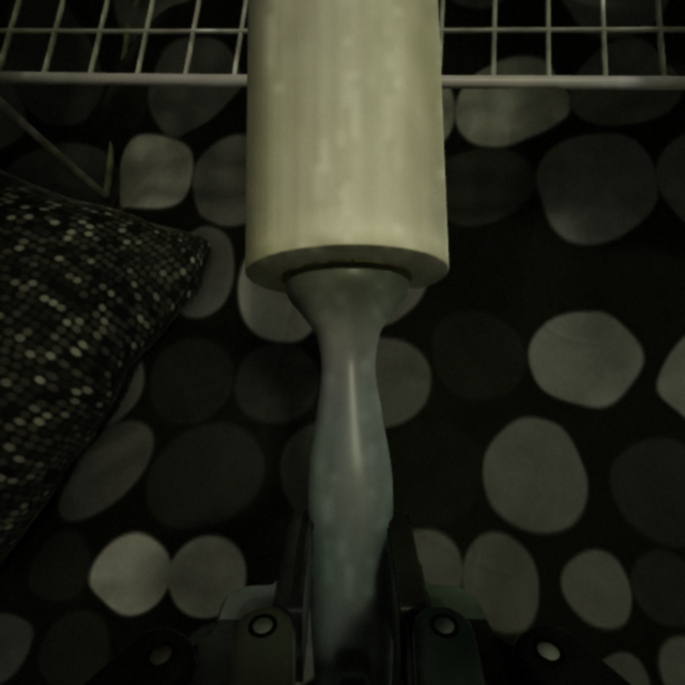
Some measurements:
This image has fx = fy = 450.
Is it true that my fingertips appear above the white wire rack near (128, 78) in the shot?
No.

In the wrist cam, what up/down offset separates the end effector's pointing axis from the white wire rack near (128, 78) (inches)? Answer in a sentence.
In the wrist view, the vertical jog that puts the tool tip in line with the white wire rack near (128, 78) is 6.7 inches up.

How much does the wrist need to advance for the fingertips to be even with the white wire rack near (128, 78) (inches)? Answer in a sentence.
Measured along the approach axis, the fingertips are short of the white wire rack near (128, 78) by 6.0 inches.

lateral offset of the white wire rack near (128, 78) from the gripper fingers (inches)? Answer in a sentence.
Lining my fingers up with the white wire rack near (128, 78) takes a sideways move of 4.6 inches to the left.

